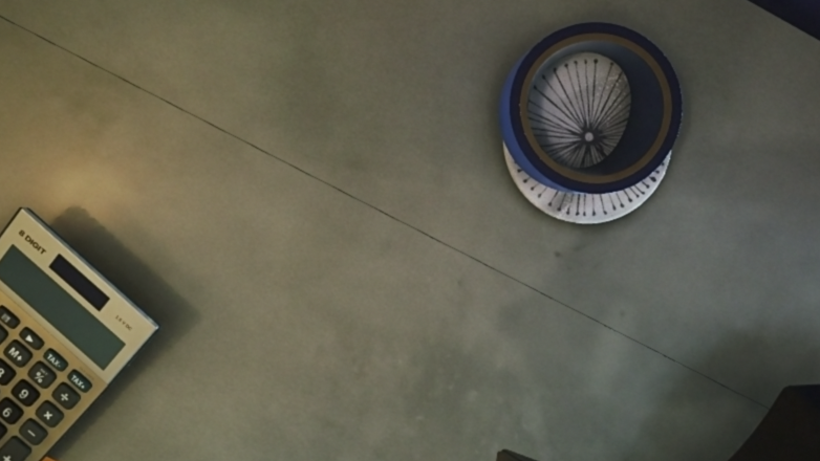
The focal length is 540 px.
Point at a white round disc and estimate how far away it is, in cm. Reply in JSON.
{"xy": [579, 89], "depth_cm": 32.7}
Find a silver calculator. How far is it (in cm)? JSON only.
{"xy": [20, 371], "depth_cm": 30.5}
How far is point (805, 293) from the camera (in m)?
0.345
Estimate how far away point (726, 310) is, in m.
0.343
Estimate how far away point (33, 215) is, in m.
0.292
